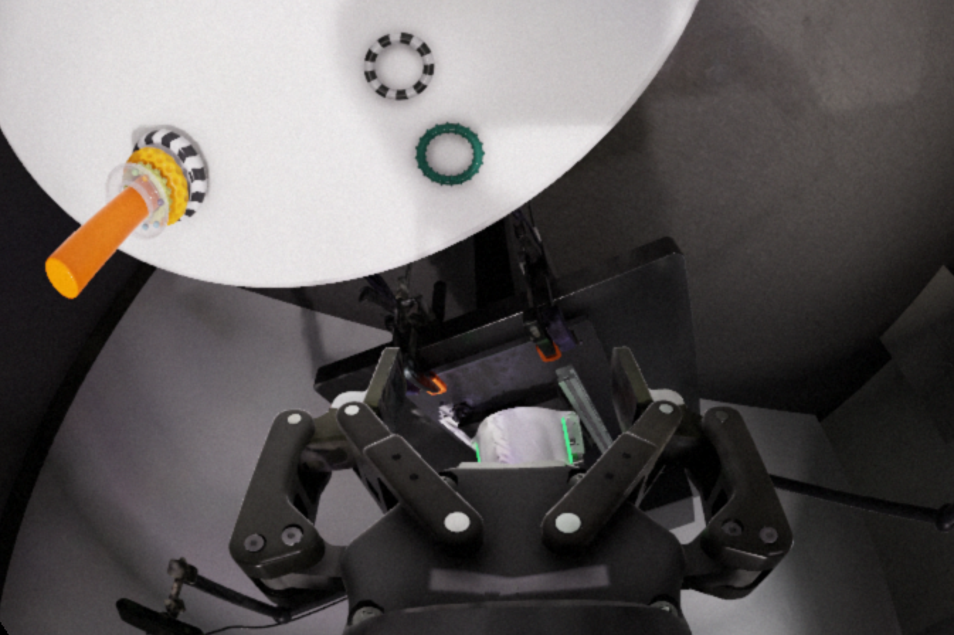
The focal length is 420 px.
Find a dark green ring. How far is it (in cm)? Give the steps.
Location: (468, 172)
Endpoints: (415, 148), (483, 158)
Apparent span = √((483 − 415)² + (158 − 148)²) = 69 px
True span ≈ 6.2 cm
Depth = focal length × true span ÷ apparent span = 420 × 6.2 ÷ 69 = 37.7 cm
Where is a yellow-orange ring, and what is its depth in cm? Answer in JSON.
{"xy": [165, 163], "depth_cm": 30.0}
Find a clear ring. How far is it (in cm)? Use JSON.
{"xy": [153, 228], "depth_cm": 30.1}
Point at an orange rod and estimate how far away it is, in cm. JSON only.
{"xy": [128, 214], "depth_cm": 26.4}
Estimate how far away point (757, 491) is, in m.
0.088
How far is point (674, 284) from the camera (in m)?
0.535
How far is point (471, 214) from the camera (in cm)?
42.1
